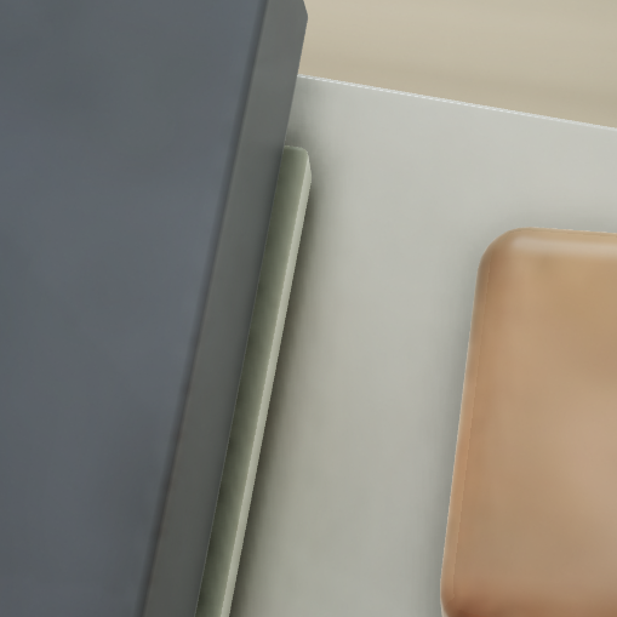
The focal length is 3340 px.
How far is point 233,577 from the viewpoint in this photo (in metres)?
0.555

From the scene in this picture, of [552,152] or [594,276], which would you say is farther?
[552,152]

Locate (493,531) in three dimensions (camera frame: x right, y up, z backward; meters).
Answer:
(0.029, -0.035, -0.525)

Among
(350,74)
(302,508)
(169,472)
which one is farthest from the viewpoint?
(350,74)

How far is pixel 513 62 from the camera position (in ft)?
4.131

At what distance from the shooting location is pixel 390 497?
563 millimetres

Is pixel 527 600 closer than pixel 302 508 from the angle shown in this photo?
Yes

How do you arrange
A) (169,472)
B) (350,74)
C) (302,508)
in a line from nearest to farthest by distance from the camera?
(169,472) → (302,508) → (350,74)

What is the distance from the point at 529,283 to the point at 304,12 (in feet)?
0.235

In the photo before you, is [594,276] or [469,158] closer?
[594,276]

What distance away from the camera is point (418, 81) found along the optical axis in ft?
4.130

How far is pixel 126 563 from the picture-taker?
51.2cm

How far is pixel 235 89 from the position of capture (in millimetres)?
543

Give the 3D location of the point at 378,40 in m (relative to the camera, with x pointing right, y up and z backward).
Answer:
(0.027, 0.102, -1.266)

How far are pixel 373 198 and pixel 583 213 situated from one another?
1.44 inches

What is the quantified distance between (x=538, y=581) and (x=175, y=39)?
10.7 centimetres

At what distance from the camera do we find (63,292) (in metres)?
0.531

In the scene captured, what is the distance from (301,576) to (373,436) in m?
0.027

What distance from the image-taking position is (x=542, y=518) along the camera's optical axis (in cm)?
52.6

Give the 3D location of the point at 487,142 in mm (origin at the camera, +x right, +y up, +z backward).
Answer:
(31, 29, -585)

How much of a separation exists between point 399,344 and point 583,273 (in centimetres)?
4.5

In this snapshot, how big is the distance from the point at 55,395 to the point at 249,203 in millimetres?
51

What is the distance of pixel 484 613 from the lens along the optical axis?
0.523 meters
